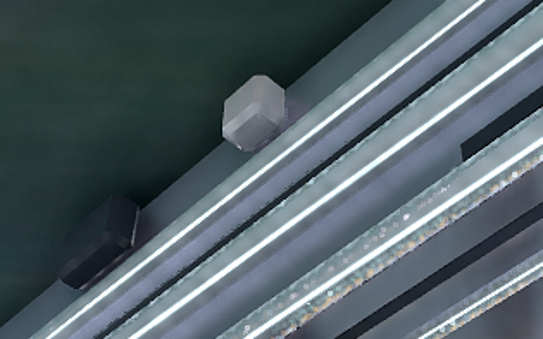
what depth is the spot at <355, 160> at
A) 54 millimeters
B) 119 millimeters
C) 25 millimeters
B
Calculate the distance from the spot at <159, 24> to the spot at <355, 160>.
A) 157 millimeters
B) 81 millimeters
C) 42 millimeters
C
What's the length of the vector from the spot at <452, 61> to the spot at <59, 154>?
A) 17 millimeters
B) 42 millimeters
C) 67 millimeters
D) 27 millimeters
C
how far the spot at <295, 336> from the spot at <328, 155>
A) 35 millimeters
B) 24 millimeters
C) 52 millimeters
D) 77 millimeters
B
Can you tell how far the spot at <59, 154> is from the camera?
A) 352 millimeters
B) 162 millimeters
B
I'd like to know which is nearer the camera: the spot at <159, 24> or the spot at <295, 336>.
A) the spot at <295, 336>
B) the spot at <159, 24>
A
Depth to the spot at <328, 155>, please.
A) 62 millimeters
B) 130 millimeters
B
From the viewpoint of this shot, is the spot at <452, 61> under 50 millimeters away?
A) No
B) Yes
A
